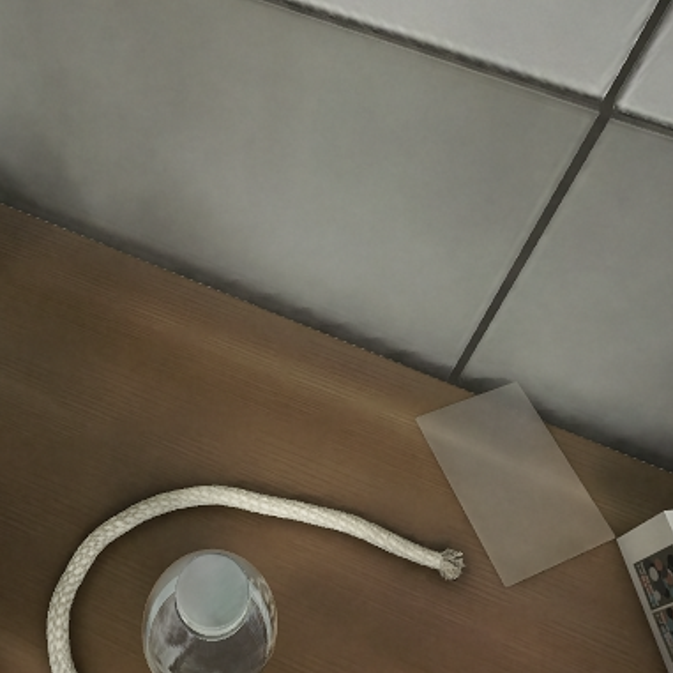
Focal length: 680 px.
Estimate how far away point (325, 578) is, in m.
0.458
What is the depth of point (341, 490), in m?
0.490
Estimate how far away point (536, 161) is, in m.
0.395
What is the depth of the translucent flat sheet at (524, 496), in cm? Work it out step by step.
Physical span ≈ 13.5 cm
Edge pixels: (472, 397), (560, 563)
Span in the image = √((560 − 472)² + (563 − 397)²) = 188 px
Distance = focal length × physical span / span in the image = 680 × 13.5 / 188 = 48.8 cm
